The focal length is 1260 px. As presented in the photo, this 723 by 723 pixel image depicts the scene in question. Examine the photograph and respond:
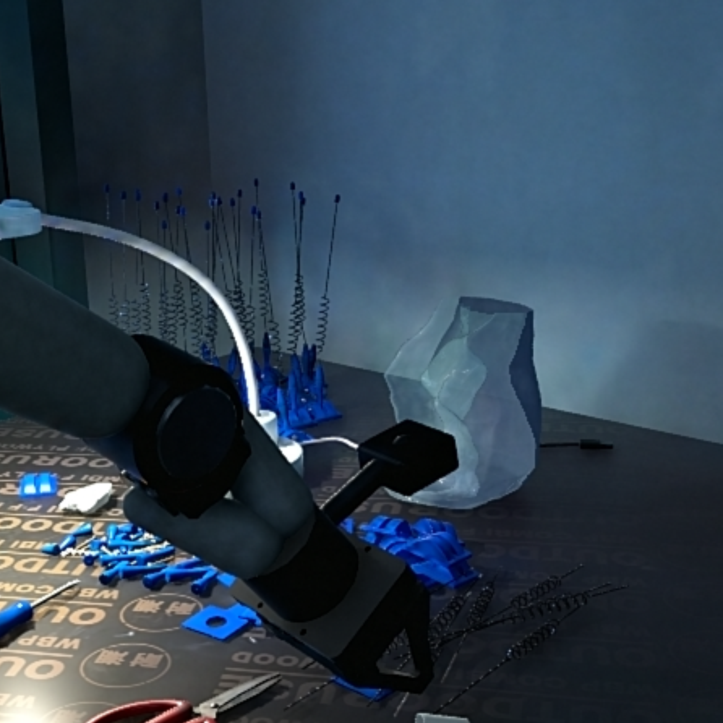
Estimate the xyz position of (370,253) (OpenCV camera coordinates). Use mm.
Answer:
(10, -134, 1576)

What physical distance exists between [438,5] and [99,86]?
438mm

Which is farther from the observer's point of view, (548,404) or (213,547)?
(548,404)

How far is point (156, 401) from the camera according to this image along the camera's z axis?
21.96 inches

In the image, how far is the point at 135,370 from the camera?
1.804ft

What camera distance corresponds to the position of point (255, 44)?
1627 millimetres

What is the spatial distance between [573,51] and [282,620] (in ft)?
2.768

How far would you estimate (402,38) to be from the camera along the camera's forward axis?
1.473 metres

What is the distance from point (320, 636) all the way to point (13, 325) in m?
0.256

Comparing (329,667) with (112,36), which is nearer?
(329,667)

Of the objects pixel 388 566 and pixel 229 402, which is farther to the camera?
pixel 388 566

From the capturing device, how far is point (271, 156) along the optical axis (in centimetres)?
165.1

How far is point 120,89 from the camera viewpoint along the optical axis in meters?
1.594

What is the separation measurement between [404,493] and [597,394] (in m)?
0.751

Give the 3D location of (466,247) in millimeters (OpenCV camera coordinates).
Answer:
(120, -132, 1478)

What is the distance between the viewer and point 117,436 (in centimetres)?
56.8

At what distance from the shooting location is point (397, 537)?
3.371ft
